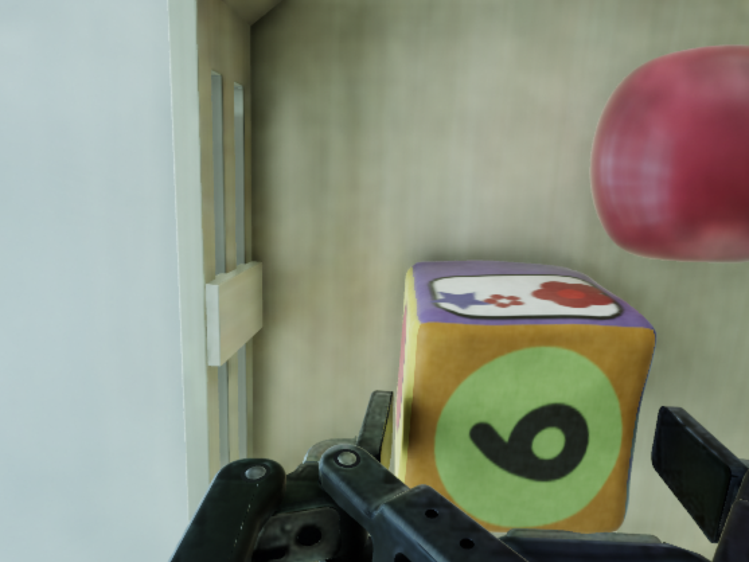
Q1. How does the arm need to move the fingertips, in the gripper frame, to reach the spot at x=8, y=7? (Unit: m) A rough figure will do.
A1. left by 0.20 meters, up by 0.15 meters and forward by 0.06 meters

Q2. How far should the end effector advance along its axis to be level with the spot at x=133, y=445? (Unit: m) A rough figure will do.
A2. 0.06 meters

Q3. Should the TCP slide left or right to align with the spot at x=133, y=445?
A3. left

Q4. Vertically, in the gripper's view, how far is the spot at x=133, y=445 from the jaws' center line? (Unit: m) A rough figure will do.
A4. down by 0.05 meters

